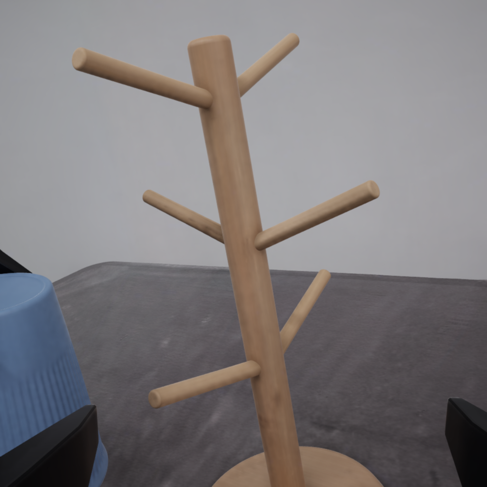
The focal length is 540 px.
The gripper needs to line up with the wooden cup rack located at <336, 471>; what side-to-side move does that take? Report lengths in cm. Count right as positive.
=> +6.4
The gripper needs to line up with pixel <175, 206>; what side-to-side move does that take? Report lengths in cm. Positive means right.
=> -5.3
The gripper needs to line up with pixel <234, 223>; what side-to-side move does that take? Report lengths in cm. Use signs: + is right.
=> -1.3
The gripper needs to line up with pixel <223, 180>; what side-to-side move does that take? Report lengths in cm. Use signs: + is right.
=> -1.9
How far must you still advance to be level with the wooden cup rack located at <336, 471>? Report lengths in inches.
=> 9.4
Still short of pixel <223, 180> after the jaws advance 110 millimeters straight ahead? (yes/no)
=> yes
